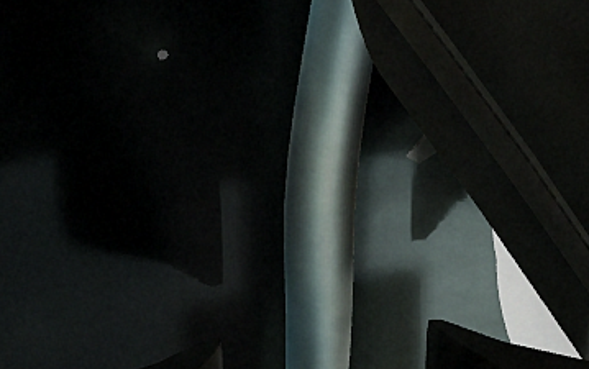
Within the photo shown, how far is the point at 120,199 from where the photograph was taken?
0.229 metres

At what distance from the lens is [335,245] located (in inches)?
8.72

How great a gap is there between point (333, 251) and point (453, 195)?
31 millimetres

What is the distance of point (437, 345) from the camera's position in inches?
8.07

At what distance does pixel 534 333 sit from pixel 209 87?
0.267ft

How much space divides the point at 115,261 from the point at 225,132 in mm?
31

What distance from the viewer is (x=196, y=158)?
23.0 cm

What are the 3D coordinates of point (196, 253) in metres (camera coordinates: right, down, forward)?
(-0.018, 0.012, 0.238)

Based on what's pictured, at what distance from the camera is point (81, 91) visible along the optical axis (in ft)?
0.715

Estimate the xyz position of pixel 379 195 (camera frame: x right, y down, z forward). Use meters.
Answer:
(0.015, 0.002, 0.240)

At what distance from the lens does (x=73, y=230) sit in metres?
0.229

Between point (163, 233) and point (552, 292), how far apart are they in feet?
0.233

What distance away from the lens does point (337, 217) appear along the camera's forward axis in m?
0.219

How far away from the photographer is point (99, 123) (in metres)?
0.222

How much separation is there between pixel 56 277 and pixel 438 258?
2.77 inches

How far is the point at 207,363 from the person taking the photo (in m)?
0.193

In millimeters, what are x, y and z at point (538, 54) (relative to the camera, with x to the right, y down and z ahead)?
(33, -18, 180)
